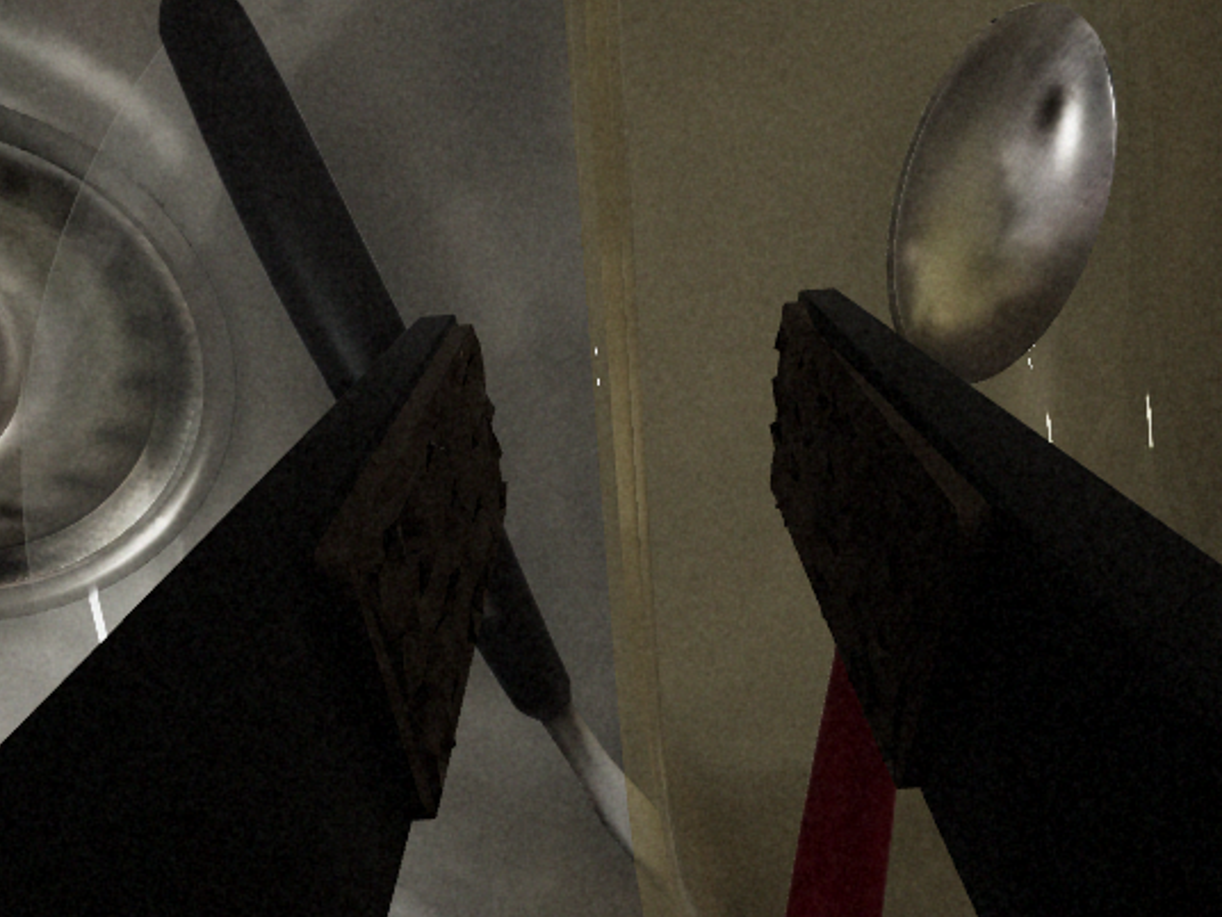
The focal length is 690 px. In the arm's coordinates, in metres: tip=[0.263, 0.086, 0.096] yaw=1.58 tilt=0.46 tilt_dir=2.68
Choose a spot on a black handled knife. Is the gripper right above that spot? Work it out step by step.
Black handled knife: pixel (340, 325)
Going straight down, the gripper lands at: (620, 413)
Gap right in the image ~ -0.035 m
Gap up in the image ~ 0.014 m
Image right, in the arm's axes = (cos(yaw), sin(yaw)) = (cos(1.58), sin(1.58)) = (-0.009, 1.000)
Image up, in the arm's axes = (-sin(yaw), cos(yaw)) = (-1.000, -0.009)
Move = gap right * image right + gap up * image up = -0.035 * (-0.009, 1.000) + 0.014 * (-1.000, -0.009) = (-0.014, -0.035) m
Goal = tip + move = (0.263, 0.086) + (-0.014, -0.035) = (0.249, 0.051) m
Distance to move = sqrt((-0.014)**2 + (-0.035)**2) = 0.038 m
Lined up (within 0.02 m)? 0.038 >= 0.02, so no
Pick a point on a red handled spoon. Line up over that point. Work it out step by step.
Red handled spoon: pixel (979, 249)
Going straight down, the gripper lands at: (620, 413)
Gap right in the image ~ 0.070 m
Gap up in the image ~ 0.024 m
Image right, in the arm's axes = (cos(yaw), sin(yaw)) = (cos(1.58), sin(1.58)) = (-0.009, 1.000)
Image up, in the arm's axes = (-sin(yaw), cos(yaw)) = (-1.000, -0.009)
Move = gap right * image right + gap up * image up = 0.070 * (-0.009, 1.000) + 0.024 * (-1.000, -0.009) = (-0.025, 0.070) m
Goal = tip + move = (0.263, 0.086) + (-0.025, 0.070) = (0.238, 0.156) m
Distance to move = sqrt((-0.025)**2 + 0.070**2) = 0.074 m
Lined up to begin with (within 0.02 m)? 0.074 >= 0.02, so no
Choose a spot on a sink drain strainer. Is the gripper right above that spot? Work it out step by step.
Sink drain strainer: pixel (21, 135)
Going straight down, the gripper lands at: (620, 413)
Gap right in the image ~ -0.085 m
Gap up in the image ~ 0.050 m
Image right, in the arm's axes = (cos(yaw), sin(yaw)) = (cos(1.58), sin(1.58)) = (-0.009, 1.000)
Image up, in the arm's axes = (-sin(yaw), cos(yaw)) = (-1.000, -0.009)
Move = gap right * image right + gap up * image up = -0.085 * (-0.009, 1.000) + 0.050 * (-1.000, -0.009) = (-0.049, -0.085) m
Goal = tip + move = (0.263, 0.086) + (-0.049, -0.085) = (0.214, 0.001) m
Distance to move = sqrt((-0.049)**2 + (-0.085)**2) = 0.098 m
Lined up (within 0.02 m)? 0.098 >= 0.02, so no
